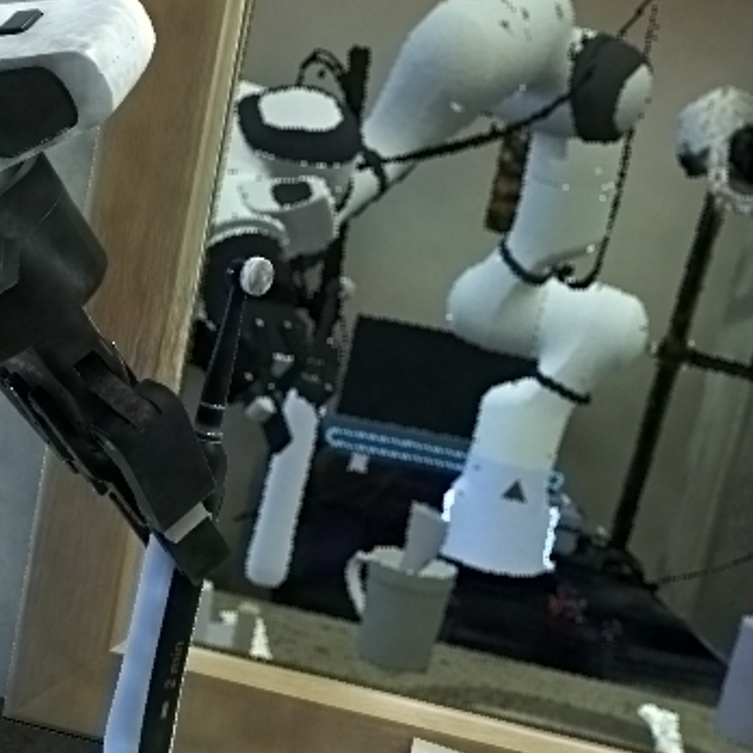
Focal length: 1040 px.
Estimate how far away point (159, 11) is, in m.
0.561
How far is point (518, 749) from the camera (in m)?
0.589
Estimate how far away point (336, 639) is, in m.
0.611
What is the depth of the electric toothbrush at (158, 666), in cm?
44.3
